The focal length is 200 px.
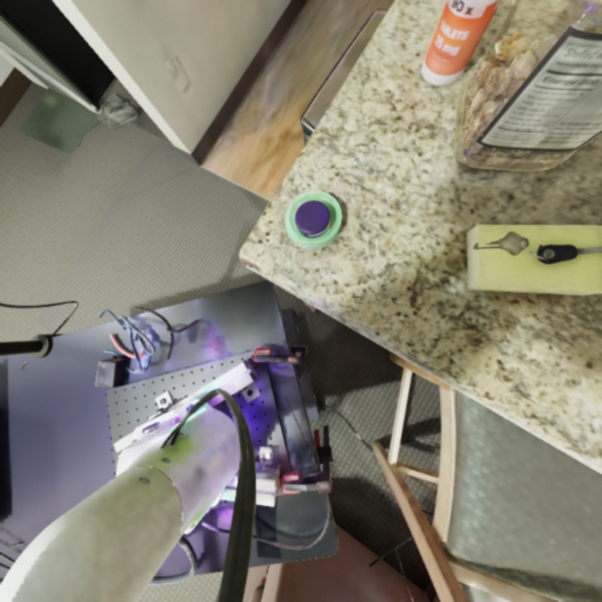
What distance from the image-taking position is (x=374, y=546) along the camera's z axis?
3.386 ft

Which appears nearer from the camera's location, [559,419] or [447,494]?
[559,419]

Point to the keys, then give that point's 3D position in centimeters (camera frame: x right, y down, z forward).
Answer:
(547, 254), at (24.7, -4.7, 20.4)

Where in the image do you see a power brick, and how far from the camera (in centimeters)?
(110, 369), 48.5 centimeters

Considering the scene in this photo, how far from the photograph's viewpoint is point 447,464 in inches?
21.56

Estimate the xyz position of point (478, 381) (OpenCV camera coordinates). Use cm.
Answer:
(18.7, 8.5, 21.5)

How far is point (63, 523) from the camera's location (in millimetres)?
186

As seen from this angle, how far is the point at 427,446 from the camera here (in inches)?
41.70

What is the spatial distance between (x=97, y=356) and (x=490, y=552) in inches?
41.46

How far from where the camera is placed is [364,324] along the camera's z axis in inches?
9.31

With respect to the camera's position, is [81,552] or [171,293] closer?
[81,552]

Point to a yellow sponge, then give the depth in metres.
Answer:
(492, 271), 0.211 metres

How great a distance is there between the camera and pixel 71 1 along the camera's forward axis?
0.713m

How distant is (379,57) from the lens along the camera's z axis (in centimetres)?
27.7

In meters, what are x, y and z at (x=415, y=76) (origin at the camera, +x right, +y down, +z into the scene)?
(0.150, -0.294, 0.267)

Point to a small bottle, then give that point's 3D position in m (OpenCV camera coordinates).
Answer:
(458, 48), at (0.173, -0.277, 0.224)

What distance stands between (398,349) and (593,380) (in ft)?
0.606

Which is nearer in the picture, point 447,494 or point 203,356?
point 203,356

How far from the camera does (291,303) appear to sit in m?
1.238

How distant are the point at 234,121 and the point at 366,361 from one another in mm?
1844

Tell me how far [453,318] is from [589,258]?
132 millimetres
